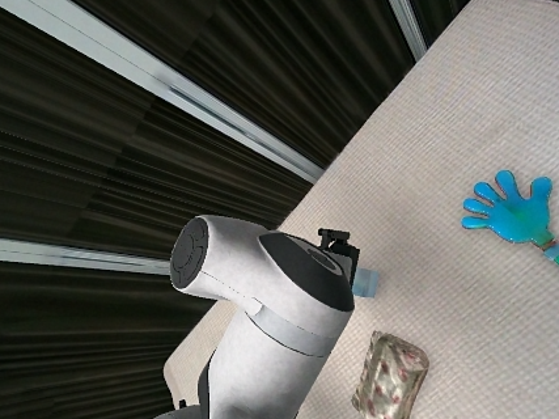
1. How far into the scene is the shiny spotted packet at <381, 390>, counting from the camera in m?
0.53 meters.
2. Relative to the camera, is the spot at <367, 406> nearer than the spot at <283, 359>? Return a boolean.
False
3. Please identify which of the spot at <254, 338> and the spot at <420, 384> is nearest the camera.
The spot at <254, 338>.
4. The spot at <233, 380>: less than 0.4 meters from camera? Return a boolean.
True
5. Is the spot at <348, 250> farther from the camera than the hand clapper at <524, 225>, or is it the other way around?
The hand clapper at <524, 225>.
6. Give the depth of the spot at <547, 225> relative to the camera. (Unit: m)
0.47 meters.
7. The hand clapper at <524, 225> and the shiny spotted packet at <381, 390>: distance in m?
0.34 meters.
